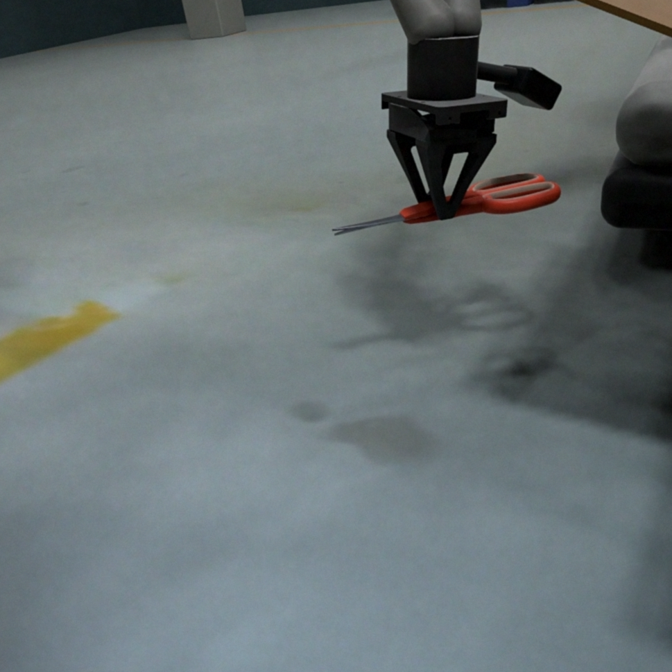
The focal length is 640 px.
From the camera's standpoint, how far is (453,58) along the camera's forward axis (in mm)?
494

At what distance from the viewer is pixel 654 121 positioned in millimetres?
651

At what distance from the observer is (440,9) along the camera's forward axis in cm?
48.6

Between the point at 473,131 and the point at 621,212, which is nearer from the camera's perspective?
the point at 473,131

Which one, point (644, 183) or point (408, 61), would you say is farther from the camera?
point (644, 183)

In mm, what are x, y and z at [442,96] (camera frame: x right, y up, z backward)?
(85, 190, -506)

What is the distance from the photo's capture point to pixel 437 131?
1.653ft

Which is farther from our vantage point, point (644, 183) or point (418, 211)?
point (644, 183)

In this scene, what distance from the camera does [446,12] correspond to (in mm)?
487

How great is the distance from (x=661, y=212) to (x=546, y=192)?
0.670 feet

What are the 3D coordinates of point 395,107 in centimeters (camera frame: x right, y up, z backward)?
(5.1, 19.4, -54.1)

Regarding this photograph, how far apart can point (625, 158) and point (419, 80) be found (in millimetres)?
342

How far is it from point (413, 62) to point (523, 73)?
100mm

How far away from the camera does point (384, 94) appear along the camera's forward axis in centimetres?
55.5

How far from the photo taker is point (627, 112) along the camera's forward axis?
0.670 meters

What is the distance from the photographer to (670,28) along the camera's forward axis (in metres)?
0.334
